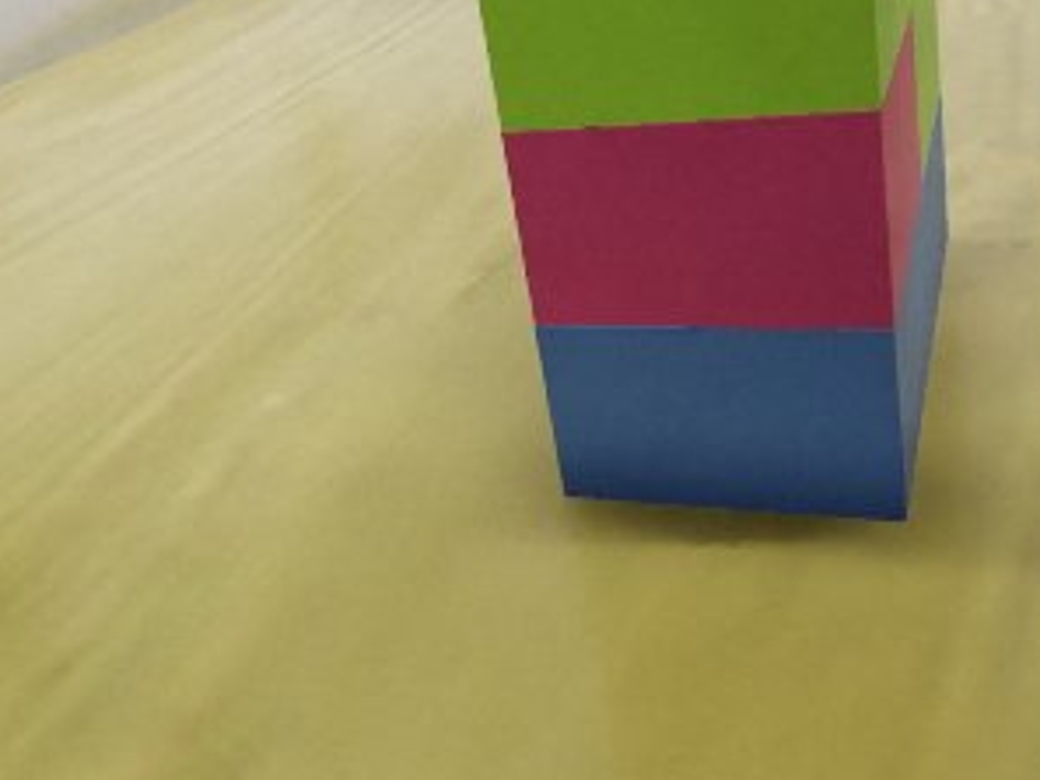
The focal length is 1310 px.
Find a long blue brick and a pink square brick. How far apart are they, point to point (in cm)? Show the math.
Long blue brick: at (849, 407), depth ~ 11.4 cm
Pink square brick: at (800, 229), depth ~ 10.9 cm
Offset across the image ~ 1.6 cm
Depth offset = 11.4 - 10.9 = 0.5 cm
Straight-line distance = sqrt(offset across the image**2 + depth offset**2) = sqrt(1.6**2 + 0.5**2) = 1.7 cm
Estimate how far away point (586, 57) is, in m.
0.111
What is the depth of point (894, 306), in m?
0.110
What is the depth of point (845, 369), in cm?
11.2
